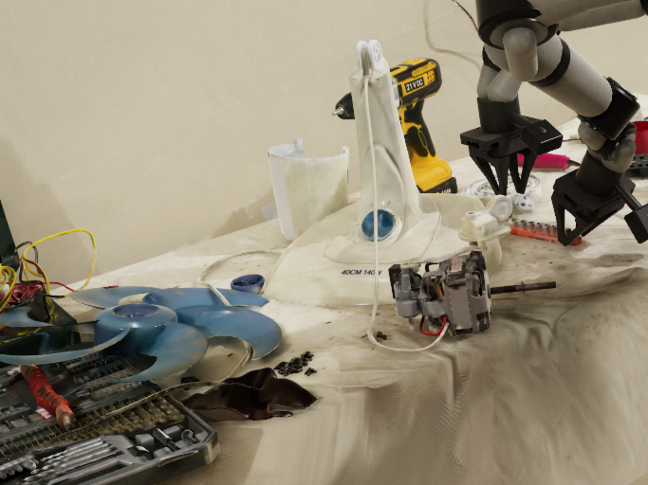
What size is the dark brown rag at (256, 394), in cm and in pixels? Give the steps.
Physical size ≈ 14.0 cm
Endpoints: (182, 404), (305, 388)
Size in the image = sqrt((305 - 182)^2 + (404 - 388)^2) = 124 px
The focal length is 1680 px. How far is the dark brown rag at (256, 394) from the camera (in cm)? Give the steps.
Distance = focal length * physical size / size in the image = 1680 * 14.0 / 124 = 189.7 cm
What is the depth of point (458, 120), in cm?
275.8
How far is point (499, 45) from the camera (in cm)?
184.8
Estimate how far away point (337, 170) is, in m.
2.41
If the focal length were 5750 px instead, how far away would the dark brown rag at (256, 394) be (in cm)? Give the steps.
Distance = focal length * physical size / size in the image = 5750 * 14.0 / 124 = 649.2 cm
